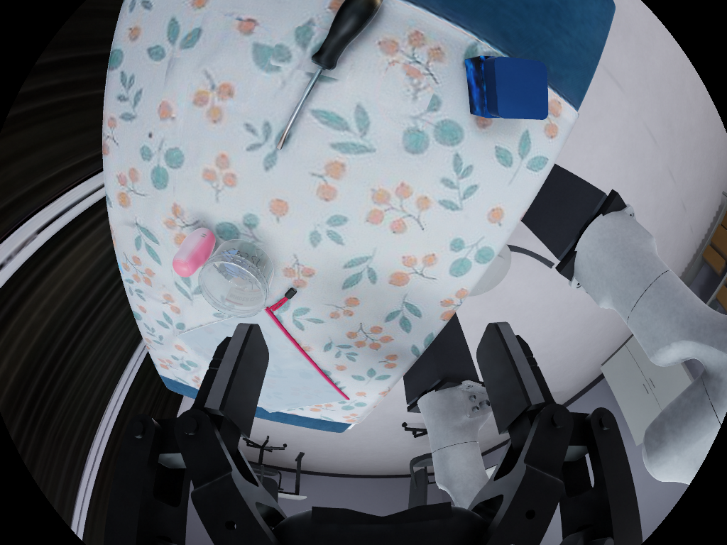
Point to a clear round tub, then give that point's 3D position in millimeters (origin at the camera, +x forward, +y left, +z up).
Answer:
(263,260), at (321, 126, 16)

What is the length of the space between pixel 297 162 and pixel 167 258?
0.258 meters

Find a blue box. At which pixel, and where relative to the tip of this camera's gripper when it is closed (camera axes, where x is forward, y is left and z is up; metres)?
(528,81), offset (0.061, -0.141, 0.190)

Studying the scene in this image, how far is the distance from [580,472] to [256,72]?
359 mm

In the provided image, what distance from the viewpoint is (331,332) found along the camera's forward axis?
43.8 cm

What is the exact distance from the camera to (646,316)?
0.201 m

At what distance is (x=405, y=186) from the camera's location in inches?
11.43

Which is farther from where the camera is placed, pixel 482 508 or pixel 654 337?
pixel 654 337

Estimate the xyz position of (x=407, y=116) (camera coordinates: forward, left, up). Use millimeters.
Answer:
(242, -45, 160)

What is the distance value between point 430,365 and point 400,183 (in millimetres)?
469

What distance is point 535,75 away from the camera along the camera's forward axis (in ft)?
0.515

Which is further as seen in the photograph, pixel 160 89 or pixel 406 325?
pixel 406 325

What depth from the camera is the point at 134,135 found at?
8.63 inches

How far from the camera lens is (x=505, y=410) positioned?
0.072 meters

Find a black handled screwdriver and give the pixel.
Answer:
[345, 20]

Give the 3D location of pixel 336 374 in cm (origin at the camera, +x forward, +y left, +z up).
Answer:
(52.1, 5.5, -20.9)

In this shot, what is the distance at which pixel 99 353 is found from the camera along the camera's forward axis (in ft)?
1.487

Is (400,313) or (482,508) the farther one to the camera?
(400,313)

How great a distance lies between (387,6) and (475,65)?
10.4 centimetres

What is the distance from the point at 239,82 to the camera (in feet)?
0.682
